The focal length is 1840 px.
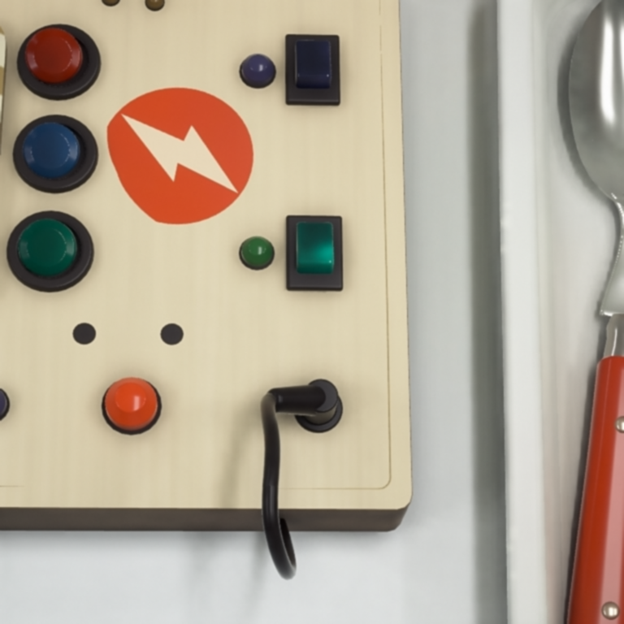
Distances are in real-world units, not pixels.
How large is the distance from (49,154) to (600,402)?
0.531 ft

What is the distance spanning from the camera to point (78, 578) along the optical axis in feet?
1.59

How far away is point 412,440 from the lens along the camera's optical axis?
50.3 centimetres

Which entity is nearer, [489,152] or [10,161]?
[10,161]

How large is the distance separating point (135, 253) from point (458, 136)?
4.22 inches

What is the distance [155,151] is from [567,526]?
0.15 meters

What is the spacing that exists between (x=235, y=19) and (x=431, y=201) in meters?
0.08

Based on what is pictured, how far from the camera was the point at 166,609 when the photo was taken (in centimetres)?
48.5

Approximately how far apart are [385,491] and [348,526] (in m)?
0.02

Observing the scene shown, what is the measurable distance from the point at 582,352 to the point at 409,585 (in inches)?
3.18

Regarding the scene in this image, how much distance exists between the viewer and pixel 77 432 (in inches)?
18.49

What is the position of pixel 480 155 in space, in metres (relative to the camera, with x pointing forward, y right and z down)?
(0.531, 0.049, -0.045)

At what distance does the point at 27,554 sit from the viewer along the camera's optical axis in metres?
0.49

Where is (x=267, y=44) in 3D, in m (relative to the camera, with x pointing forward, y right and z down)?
(0.508, -0.012, -0.074)

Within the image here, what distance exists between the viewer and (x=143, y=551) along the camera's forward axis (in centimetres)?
48.9

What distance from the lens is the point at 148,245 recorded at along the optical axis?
1.597 feet

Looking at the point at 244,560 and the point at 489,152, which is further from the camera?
the point at 489,152

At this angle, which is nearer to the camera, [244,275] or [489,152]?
[244,275]

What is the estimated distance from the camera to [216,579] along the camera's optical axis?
1.601 ft

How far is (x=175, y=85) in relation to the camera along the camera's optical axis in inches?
19.77

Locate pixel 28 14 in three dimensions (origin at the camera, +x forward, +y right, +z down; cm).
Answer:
(50.7, -7.8, -8.2)
